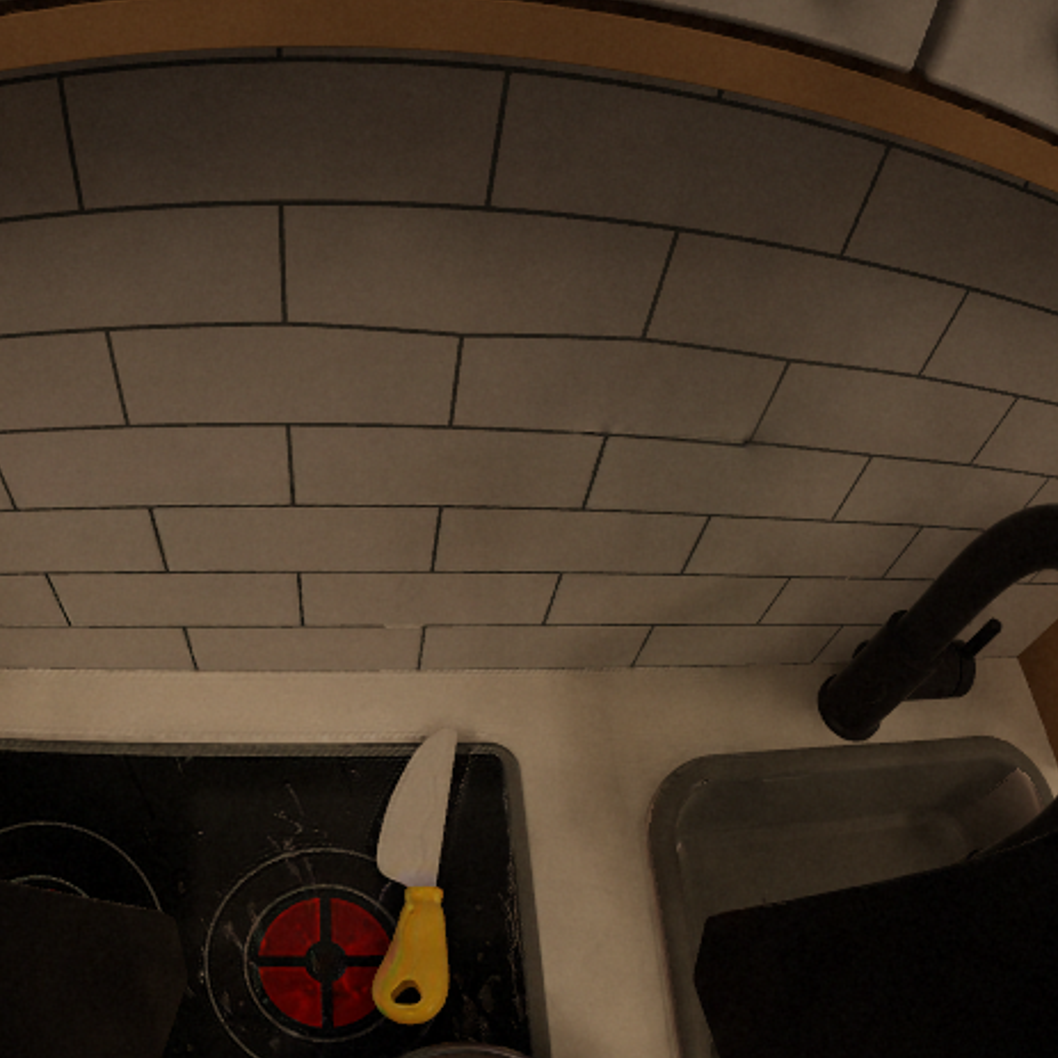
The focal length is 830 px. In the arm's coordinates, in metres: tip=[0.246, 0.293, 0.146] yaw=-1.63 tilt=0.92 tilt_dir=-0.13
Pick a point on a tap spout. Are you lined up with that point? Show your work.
Tap spout: at (974, 586)
Spot straight below the gripper: (386, 1050)
Offset right in the image ≈ 0.216 m
Offset up in the image ≈ 0.141 m
Image right, in the arm's axes = (cos(yaw), sin(yaw)) = (cos(-1.63), sin(-1.63)) = (-0.059, -0.998)
Image up, in the arm's axes = (-sin(yaw), cos(yaw)) = (0.998, -0.059)
Move = offset right × image right + offset up × image up = 0.216 × (-0.059, -0.998) + 0.141 × (0.998, -0.059) = (0.128, -0.224) m
Goal = tip + move = (0.246, 0.293) + (0.128, -0.224) = (0.374, 0.069) m
Length of the move = √(0.128² + (-0.224)²) = 0.258 m
Lined up (within 0.02 m)? 0.258 ≥ 0.02, so no
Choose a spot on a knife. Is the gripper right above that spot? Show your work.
Knife: at (412, 798)
Spot straight below the gripper: (386, 1050)
Offset right in the image ≈ 0.008 m
Offset up in the image ≈ 0.100 m
Image right, in the arm's axes = (cos(yaw), sin(yaw)) = (cos(-1.63), sin(-1.63)) = (-0.059, -0.998)
Image up, in the arm's axes = (-sin(yaw), cos(yaw)) = (0.998, -0.059)
Move = offset right × image right + offset up × image up = 0.008 × (-0.059, -0.998) + 0.100 × (0.998, -0.059) = (0.099, -0.014) m
Goal = tip + move = (0.246, 0.293) + (0.099, -0.014) = (0.345, 0.279) m
Length of the move = √(0.099² + (-0.014)²) = 0.100 m
Lined up (within 0.02 m)? 0.100 ≥ 0.02, so no
